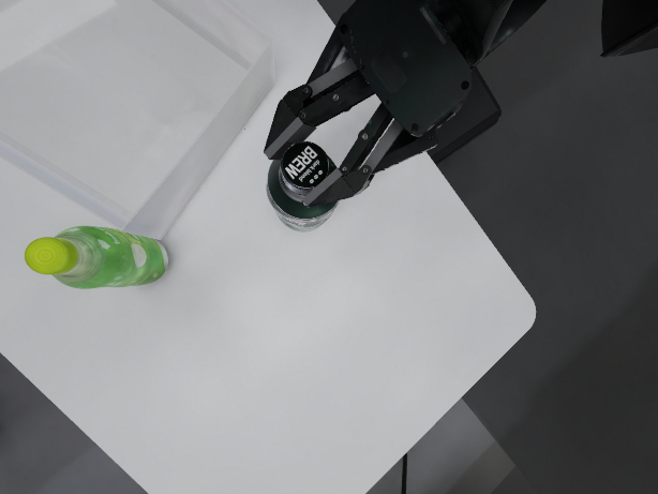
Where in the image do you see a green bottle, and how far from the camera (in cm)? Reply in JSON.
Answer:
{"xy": [124, 262], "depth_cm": 31.5}

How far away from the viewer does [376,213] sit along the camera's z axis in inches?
17.78

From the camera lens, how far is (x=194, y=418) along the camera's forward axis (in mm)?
407

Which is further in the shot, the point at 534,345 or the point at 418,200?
the point at 534,345

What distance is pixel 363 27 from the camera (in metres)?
0.178

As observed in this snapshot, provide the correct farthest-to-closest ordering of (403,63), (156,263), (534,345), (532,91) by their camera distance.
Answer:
(532,91)
(534,345)
(156,263)
(403,63)

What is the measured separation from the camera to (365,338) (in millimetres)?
437

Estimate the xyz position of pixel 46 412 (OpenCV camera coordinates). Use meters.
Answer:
(-0.942, 0.562, 1.086)

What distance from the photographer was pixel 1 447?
106.5cm

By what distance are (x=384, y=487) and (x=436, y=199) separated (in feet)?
4.267

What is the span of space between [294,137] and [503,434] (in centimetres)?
162.2

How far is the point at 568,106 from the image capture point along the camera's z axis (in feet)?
4.653

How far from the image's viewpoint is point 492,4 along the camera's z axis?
139 mm

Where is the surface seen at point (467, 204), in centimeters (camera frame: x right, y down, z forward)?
(63.3, -19.1, 131.9)

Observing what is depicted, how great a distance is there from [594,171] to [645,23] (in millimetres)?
1734

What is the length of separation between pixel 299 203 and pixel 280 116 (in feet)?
0.225

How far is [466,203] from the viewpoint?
4.325 ft

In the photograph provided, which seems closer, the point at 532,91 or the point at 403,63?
the point at 403,63
